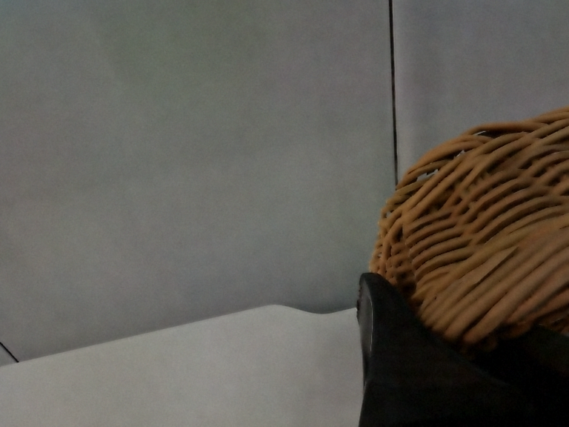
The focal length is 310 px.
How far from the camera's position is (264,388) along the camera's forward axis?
9.45 inches

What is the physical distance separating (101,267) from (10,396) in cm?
14.2

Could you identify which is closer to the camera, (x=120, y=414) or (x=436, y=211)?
(x=436, y=211)

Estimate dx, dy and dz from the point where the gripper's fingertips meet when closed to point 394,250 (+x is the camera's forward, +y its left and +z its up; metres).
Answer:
(0.007, -0.001, 0.015)

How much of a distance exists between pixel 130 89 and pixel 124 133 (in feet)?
0.107

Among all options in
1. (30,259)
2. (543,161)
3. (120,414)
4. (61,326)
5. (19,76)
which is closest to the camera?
(543,161)

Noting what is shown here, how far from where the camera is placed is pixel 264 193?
0.877ft

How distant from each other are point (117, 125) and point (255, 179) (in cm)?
10.9

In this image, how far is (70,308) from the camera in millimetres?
295

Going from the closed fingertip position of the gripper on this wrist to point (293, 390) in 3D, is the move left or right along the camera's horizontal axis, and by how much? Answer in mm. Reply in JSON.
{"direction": "left", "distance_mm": 37}

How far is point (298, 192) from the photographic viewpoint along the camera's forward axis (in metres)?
0.271

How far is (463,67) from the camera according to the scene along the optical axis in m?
0.241

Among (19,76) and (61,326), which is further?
(61,326)

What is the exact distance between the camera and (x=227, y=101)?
0.231 meters

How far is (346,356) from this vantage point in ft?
0.823

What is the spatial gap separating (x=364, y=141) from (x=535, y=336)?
20.5 centimetres

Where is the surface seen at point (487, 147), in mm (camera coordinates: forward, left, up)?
(105, -69, 22)

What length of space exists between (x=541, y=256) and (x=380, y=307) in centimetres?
3.9

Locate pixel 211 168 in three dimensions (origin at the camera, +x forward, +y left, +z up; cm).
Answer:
(25.2, 5.9, 3.6)

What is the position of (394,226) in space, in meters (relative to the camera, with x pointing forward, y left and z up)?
(0.121, -0.043, -0.005)

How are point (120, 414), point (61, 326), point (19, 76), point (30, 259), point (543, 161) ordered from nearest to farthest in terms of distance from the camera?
point (543, 161) → point (19, 76) → point (120, 414) → point (30, 259) → point (61, 326)

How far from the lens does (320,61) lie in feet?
0.746

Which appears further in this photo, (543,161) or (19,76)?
(19,76)

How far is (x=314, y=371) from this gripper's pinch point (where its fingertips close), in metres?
0.157

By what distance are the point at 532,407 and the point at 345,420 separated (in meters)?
0.198

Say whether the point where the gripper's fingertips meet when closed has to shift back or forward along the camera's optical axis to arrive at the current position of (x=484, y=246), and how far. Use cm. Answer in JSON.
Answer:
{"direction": "back", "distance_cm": 3.7}

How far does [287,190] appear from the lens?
0.269 m
